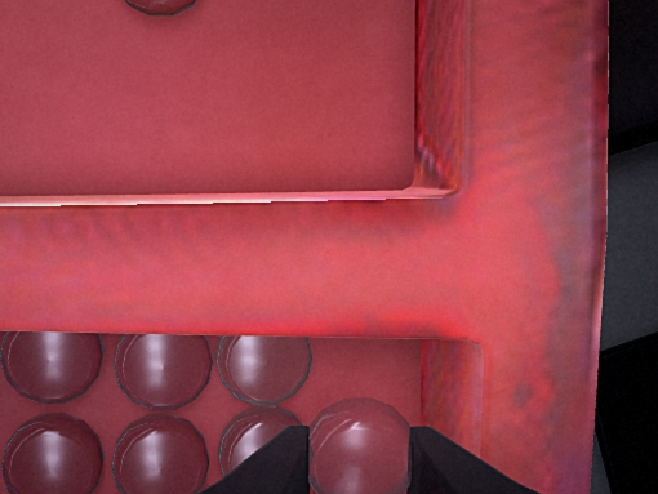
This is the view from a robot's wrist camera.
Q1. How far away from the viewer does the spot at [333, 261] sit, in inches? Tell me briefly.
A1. Looks like 4.9 in.

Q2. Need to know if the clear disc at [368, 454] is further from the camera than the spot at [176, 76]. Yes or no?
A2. No

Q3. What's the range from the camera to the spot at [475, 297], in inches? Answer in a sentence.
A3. I'd say 5.1 in.

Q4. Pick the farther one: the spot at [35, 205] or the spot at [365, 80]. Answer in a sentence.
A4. The spot at [365, 80] is farther.

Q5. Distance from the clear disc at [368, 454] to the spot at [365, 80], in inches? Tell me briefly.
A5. About 2.3 in apart.

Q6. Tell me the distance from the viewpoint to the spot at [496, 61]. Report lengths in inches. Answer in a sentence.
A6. The camera is 5.0 in from the spot at [496, 61].

